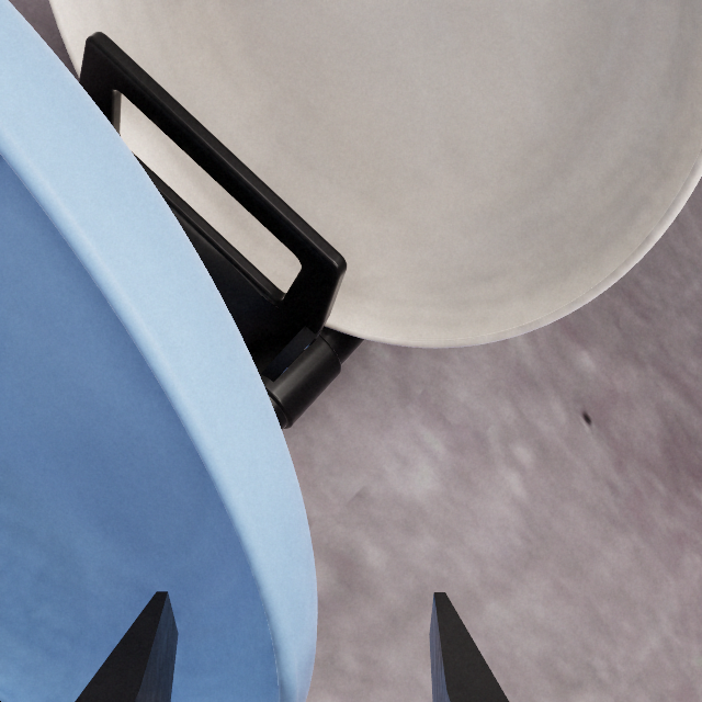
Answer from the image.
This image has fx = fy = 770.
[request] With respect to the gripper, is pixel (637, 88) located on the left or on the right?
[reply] right
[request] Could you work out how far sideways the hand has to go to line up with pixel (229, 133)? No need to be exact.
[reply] left by 0.04 m
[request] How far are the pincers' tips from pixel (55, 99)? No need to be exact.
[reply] 0.07 m
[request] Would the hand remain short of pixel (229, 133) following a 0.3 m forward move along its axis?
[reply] no
